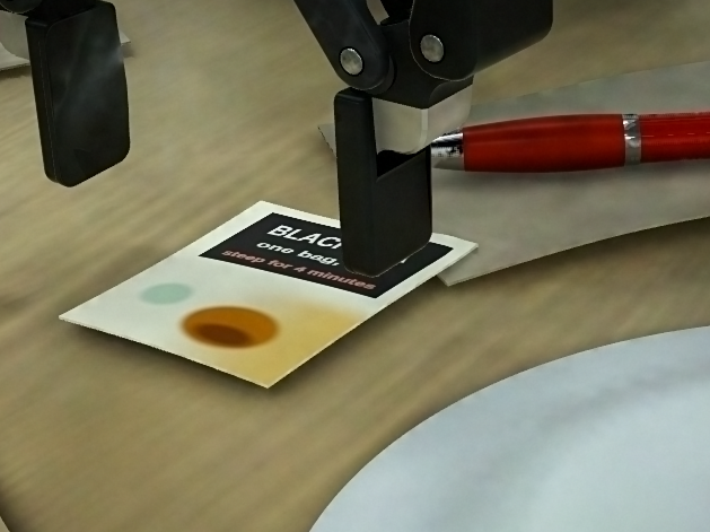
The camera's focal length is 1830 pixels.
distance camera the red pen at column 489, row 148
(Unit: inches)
The range from the camera to the red pen at column 489, row 148 is 16.5in.
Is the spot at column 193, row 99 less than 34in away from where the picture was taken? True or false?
True.
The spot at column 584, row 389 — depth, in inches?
From where the picture was taken, the spot at column 584, row 389 is about 13.2in away.
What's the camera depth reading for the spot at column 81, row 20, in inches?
Along the camera's viewing axis, the spot at column 81, row 20 is 15.3in out.
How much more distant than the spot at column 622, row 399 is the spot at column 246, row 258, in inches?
How much farther the spot at column 246, row 258 is than the spot at column 622, row 399 from the camera: 2.8in.
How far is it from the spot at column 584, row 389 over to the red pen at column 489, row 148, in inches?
The distance of the spot at column 584, row 389 from the red pen at column 489, row 148 is about 3.9in.
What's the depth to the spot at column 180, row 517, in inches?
From where the picture was taken, the spot at column 180, row 517 is about 12.3in away.
